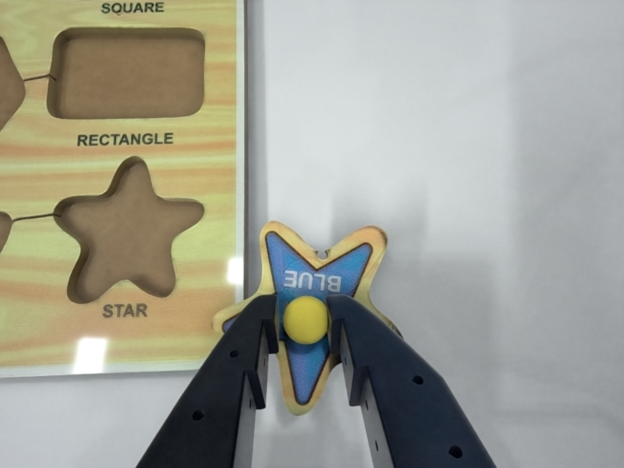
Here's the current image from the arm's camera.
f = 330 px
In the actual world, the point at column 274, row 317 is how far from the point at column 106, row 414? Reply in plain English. About 7.5 cm.
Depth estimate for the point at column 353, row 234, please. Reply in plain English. Depth: 7.6 cm.
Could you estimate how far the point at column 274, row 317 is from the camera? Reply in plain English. About 6.1 cm.
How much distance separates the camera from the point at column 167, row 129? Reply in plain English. It's roughly 10.2 cm from the lens.
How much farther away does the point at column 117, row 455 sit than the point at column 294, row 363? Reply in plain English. Around 2.4 cm, I think.
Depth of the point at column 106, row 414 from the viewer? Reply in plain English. That's 9.7 cm.
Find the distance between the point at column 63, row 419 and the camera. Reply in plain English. The camera is 9.6 cm from the point at column 63, row 419.
